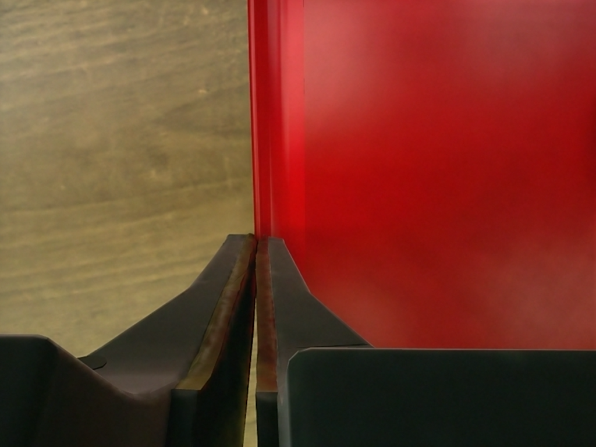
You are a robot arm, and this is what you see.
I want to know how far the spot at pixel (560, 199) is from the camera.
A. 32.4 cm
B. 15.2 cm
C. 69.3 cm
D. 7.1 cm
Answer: B
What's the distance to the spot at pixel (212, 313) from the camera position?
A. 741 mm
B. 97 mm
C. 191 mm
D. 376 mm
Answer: B
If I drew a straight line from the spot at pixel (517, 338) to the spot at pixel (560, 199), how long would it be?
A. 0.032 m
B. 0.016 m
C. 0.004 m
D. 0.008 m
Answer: A
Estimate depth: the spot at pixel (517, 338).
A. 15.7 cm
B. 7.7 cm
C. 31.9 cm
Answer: A
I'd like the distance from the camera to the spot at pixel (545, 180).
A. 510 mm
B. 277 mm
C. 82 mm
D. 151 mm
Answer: D
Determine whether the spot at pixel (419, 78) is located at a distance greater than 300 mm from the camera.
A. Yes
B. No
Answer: B
